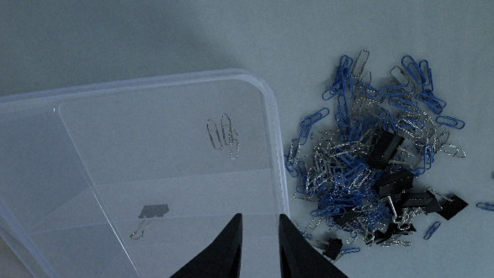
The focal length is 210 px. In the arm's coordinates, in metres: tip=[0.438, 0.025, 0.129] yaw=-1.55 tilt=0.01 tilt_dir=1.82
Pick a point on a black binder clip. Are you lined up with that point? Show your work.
Black binder clip: at (386, 143)
Going straight down, the gripper lands at: (262, 150)
Offset right in the picture ≈ 0.101 m
Offset up in the picture ≈ 0.016 m
Picture right, in the arm's axes = (cos(yaw), sin(yaw)) = (cos(-1.55), sin(-1.55)) = (0.021, -1.000)
Picture up, in the arm's axes = (-sin(yaw), cos(yaw)) = (1.000, 0.021)
Move = offset right × picture right + offset up × picture up = 0.101 × (0.021, -1.000) + 0.016 × (1.000, 0.021) = (0.018, -0.101) m
New position = tip + move = (0.438, 0.025) + (0.018, -0.101) = (0.456, -0.076) m
Distance to move = √(0.018² + (-0.101)²) = 0.103 m
Lined up (within 0.02 m)? 0.103 ≥ 0.02, so no
